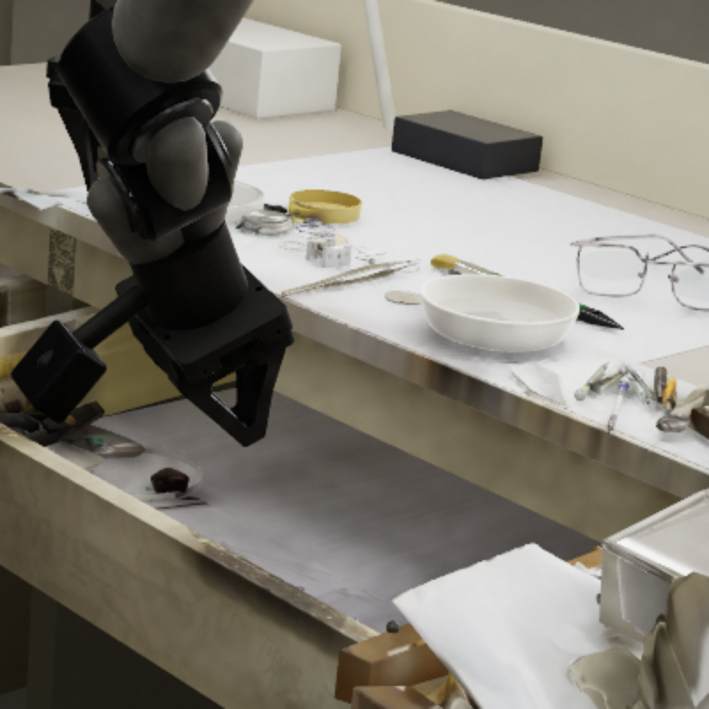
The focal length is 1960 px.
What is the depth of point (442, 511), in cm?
146.6
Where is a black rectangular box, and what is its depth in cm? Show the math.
Position in the image: (470, 151)
Edge pixels: (393, 124), (538, 165)
Size in pixels = sqrt((538 - 393)**2 + (165 - 124)**2) = 151 px
Physical size ~ 13.6 cm
Depth = focal length * physical size / size in pixels = 1960 * 13.6 / 151 = 176.5 cm
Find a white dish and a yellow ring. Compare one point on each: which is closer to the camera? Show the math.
White dish: at (470, 307), depth ~ 132.3 cm
Yellow ring: at (328, 202), depth ~ 158.8 cm
Depths: 132.3 < 158.8
Closer: white dish
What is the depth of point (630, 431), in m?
1.147
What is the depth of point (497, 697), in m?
0.934
